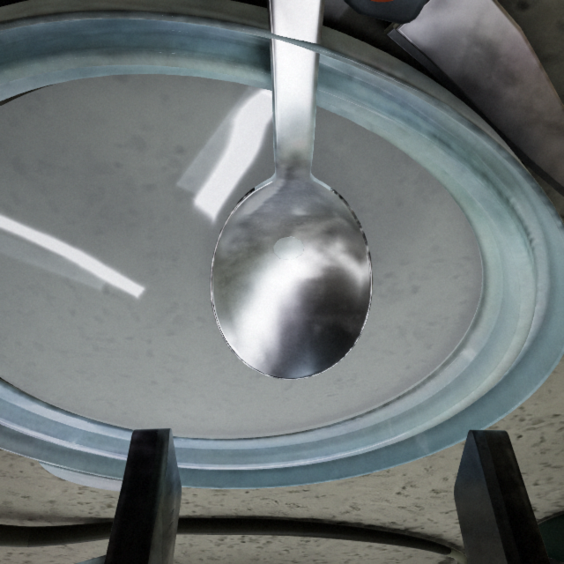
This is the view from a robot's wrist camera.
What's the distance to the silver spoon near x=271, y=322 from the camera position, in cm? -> 16.9cm.
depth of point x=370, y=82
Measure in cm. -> 11.3cm.
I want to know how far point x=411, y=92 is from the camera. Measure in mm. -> 105mm.
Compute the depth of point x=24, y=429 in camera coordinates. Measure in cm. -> 21.5cm.
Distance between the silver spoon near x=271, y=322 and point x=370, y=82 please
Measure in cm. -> 7.5cm.
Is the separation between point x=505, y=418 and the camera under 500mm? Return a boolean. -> True
